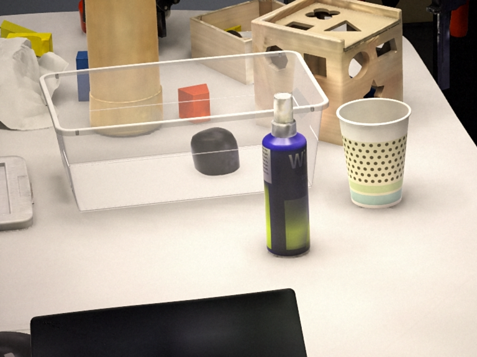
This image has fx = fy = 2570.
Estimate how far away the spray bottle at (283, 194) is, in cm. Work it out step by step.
Physical size ≈ 5.0 cm
Edge pixels: (264, 195), (308, 193)
Size in the image = √((308 - 264)² + (195 - 193)²) = 44 px
Depth = focal length × physical size / size in the image = 2570 × 5.0 / 44 = 292.0 cm
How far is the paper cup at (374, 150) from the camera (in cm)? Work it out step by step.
Physical size ≈ 13.5 cm
Edge pixels: (374, 97), (374, 208)
Size in the image = 208 - 97 = 111 px
Depth = focal length × physical size / size in the image = 2570 × 13.5 / 111 = 312.6 cm
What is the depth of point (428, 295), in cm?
284.8
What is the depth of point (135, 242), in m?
2.996
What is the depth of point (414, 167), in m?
3.185
